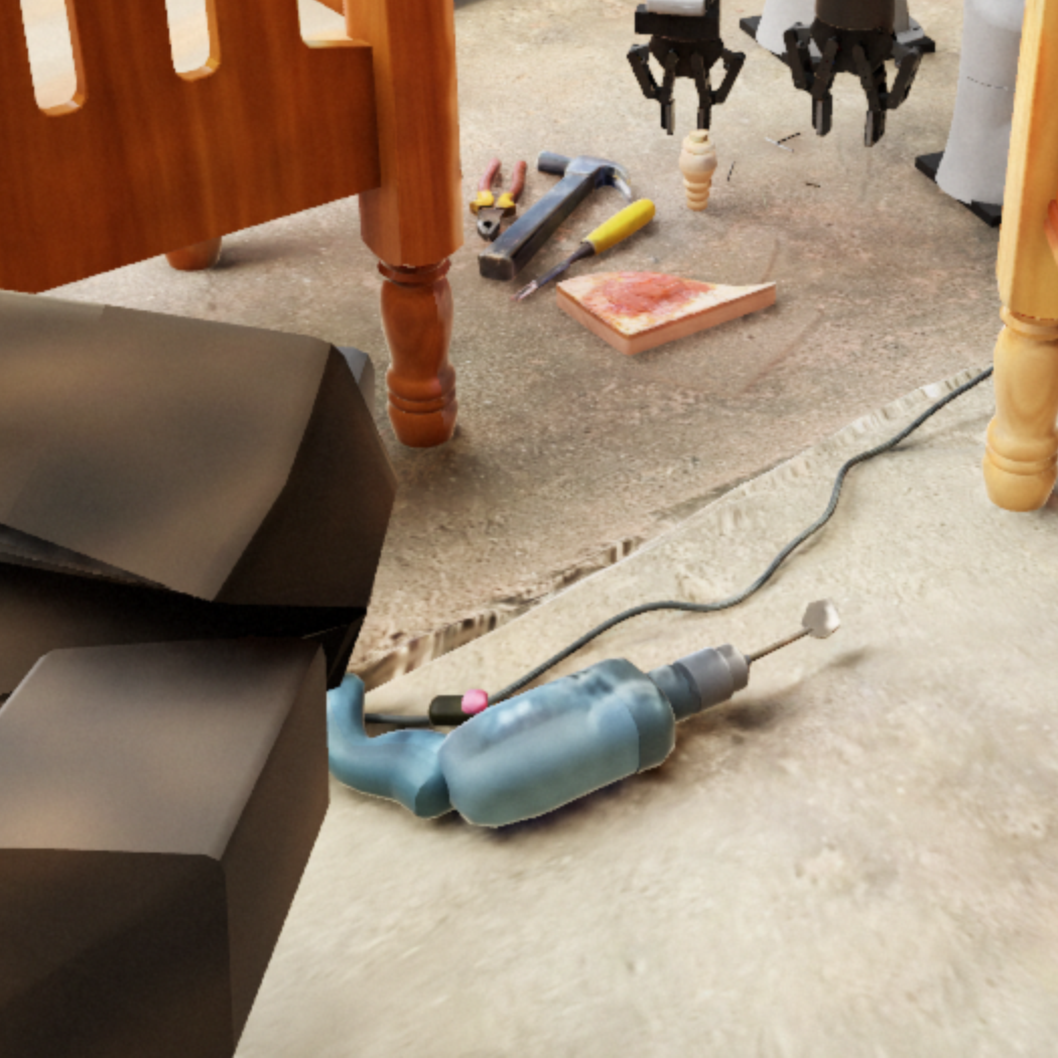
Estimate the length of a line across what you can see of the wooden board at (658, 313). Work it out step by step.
Real size ≈ 18.6 cm
Edges: (568, 313), (747, 313)
Apparent size = 747 − 568 = 179 px
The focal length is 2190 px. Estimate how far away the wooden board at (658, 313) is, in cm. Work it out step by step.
Depth = focal length × real size / apparent size = 2190 × 18.6 / 179 = 227.6 cm
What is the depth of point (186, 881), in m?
0.86
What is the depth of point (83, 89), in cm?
167.5
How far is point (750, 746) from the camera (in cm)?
163.2
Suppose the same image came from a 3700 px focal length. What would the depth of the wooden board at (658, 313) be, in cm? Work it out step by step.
Depth = focal length × real size / apparent size = 3700 × 18.6 / 179 = 384.5 cm
